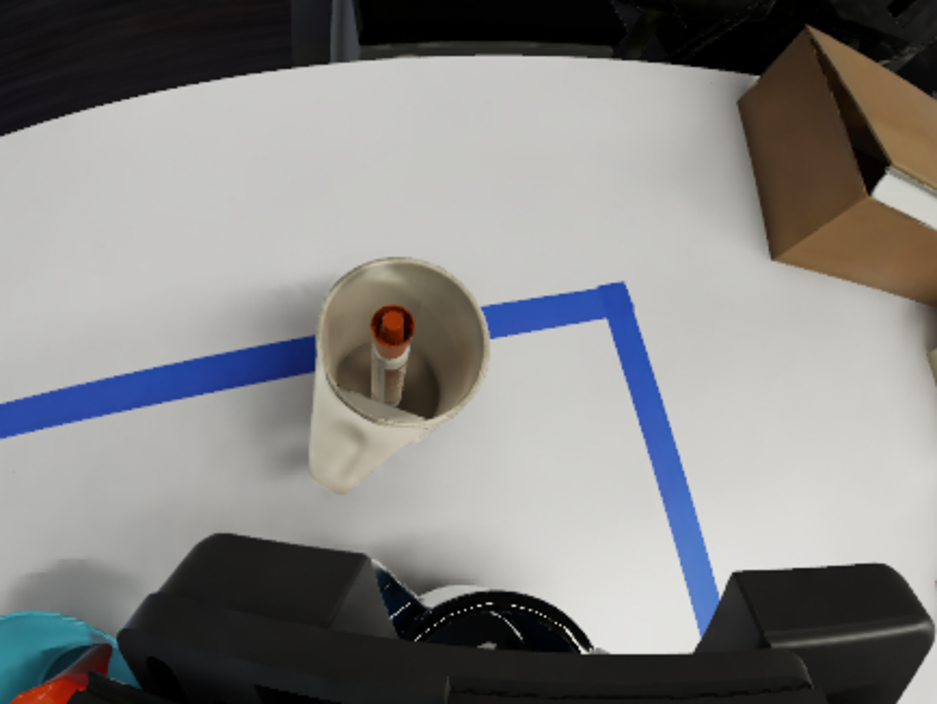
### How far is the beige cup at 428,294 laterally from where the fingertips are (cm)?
left by 6.4 cm

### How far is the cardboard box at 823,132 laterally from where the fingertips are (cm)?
right by 22.1 cm

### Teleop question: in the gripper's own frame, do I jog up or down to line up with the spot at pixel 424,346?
up

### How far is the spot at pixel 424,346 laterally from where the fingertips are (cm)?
left by 7.9 cm

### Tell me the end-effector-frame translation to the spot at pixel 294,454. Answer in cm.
left by 15.3 cm, down by 2.8 cm, forward by 15.9 cm

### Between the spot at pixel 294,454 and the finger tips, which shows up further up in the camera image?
the spot at pixel 294,454

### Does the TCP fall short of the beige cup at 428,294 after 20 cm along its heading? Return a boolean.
false

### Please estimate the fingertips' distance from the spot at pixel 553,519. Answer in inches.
about 7.9 in

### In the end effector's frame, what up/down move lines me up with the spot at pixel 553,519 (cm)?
down by 8.2 cm

